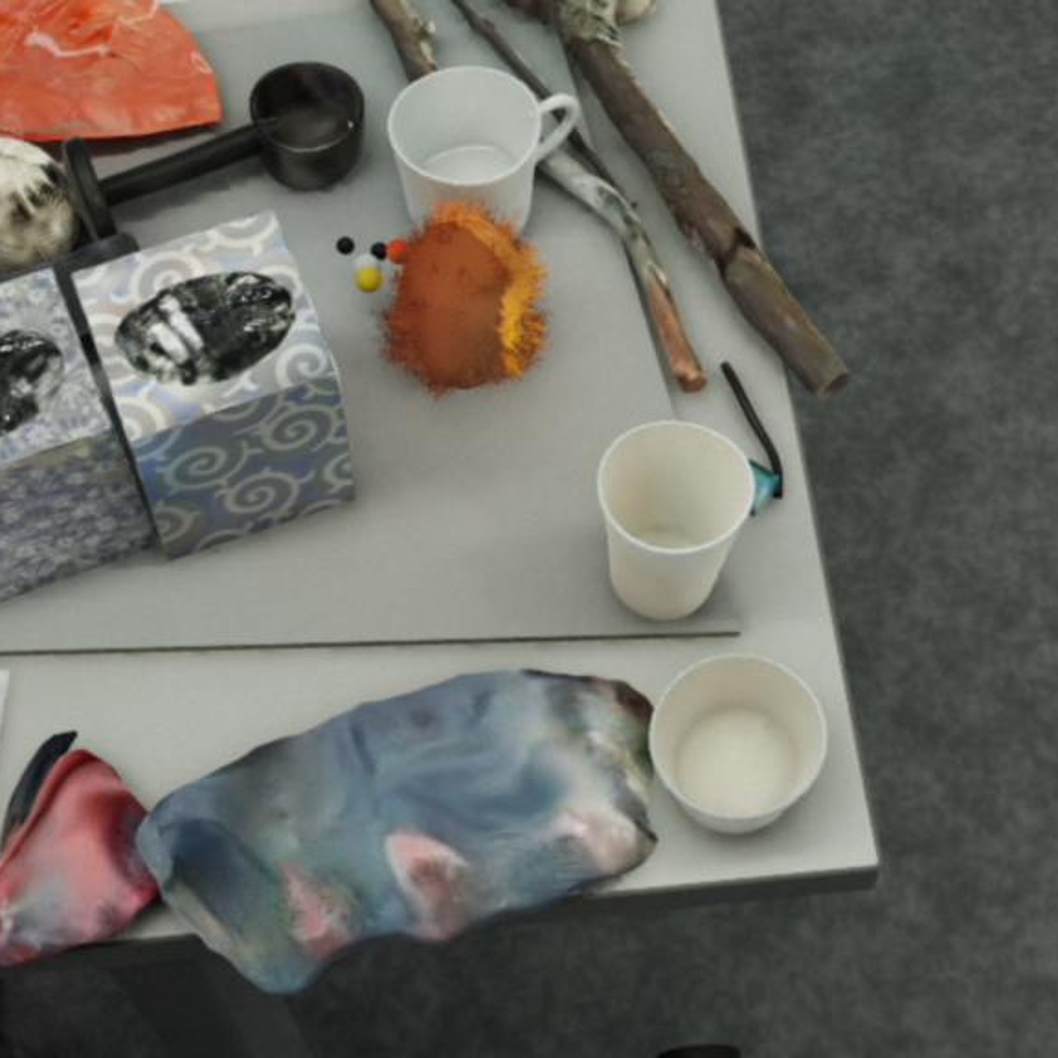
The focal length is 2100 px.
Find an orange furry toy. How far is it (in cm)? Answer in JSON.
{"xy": [454, 311], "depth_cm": 114.8}
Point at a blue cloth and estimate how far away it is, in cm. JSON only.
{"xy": [241, 838], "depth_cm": 103.8}
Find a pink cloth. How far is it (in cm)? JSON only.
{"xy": [81, 823], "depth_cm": 106.3}
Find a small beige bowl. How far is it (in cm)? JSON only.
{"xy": [733, 720], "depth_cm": 109.6}
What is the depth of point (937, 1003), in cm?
177.5
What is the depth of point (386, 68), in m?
1.326
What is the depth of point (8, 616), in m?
1.147
